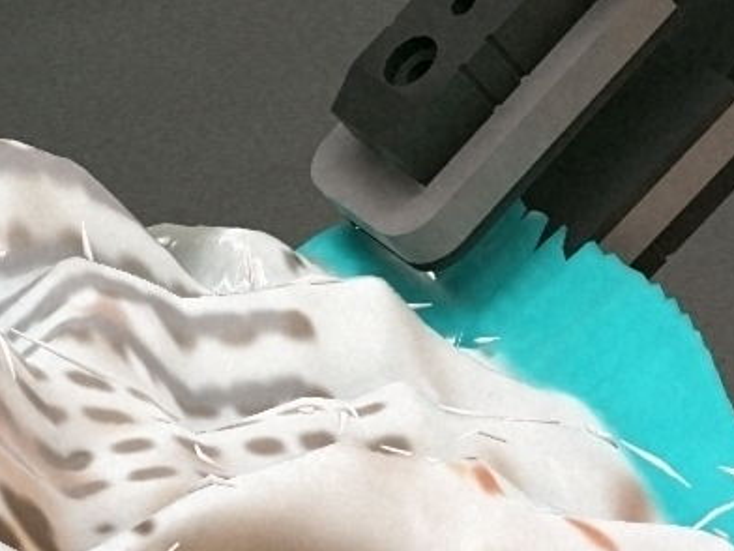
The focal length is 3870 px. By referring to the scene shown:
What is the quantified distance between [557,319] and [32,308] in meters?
0.076

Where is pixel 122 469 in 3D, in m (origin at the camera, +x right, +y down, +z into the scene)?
(-0.020, 0.016, 0.310)

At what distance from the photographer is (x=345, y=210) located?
0.399m

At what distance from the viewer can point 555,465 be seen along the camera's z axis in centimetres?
34.2

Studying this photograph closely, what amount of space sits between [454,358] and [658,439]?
22 millimetres

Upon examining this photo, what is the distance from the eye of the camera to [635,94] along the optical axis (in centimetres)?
40.9

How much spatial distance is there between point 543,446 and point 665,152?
0.216 ft

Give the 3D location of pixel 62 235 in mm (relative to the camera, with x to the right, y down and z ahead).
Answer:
(-27, -4, 344)

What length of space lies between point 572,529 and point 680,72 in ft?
0.350

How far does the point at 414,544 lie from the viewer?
301mm

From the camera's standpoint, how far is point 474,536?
11.96 inches

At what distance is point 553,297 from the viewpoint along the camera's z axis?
0.395 m

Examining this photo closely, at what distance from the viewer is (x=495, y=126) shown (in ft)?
1.281

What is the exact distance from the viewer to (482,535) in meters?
0.304

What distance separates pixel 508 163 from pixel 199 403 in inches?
2.54

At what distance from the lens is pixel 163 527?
0.949 ft

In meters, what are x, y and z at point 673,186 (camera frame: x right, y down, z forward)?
(0.032, -0.009, 0.402)
